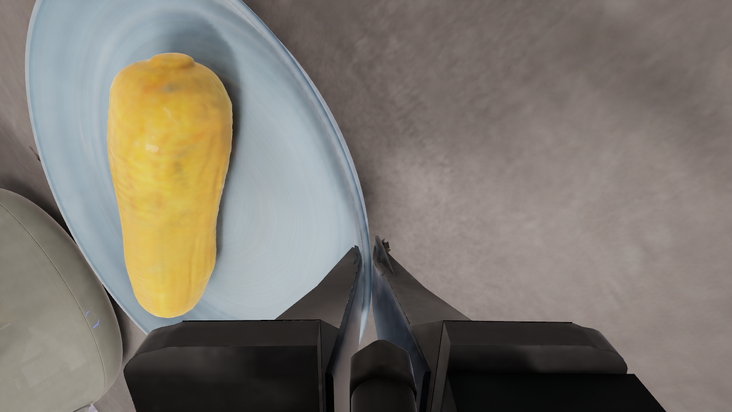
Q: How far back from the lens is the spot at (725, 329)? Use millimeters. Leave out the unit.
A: 130
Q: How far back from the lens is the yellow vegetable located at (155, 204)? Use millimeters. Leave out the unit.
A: 138
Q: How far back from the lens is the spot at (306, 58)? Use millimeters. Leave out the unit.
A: 170
